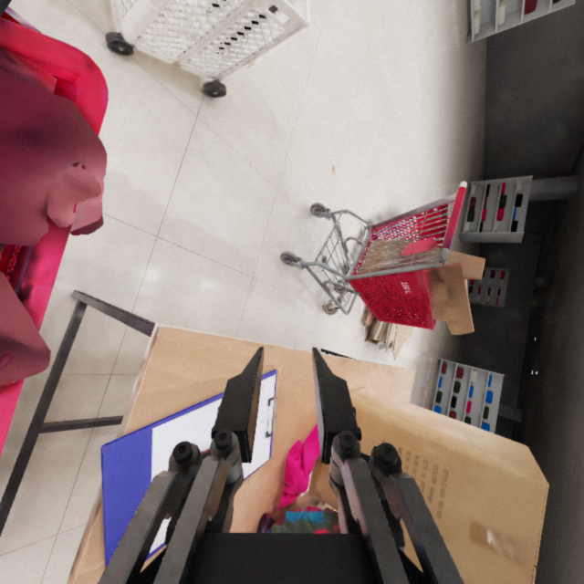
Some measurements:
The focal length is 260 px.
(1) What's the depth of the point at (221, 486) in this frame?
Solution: The point at (221, 486) lies at roughly 8.2 cm from the camera.
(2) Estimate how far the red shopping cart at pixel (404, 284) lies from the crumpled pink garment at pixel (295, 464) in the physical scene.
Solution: Going straight from the crumpled pink garment at pixel (295, 464) to the red shopping cart at pixel (404, 284) covers 107.8 cm.
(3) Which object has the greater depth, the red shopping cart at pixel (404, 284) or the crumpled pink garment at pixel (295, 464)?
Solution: Comparing the crumpled pink garment at pixel (295, 464) and the red shopping cart at pixel (404, 284), the more distant object is the red shopping cart.
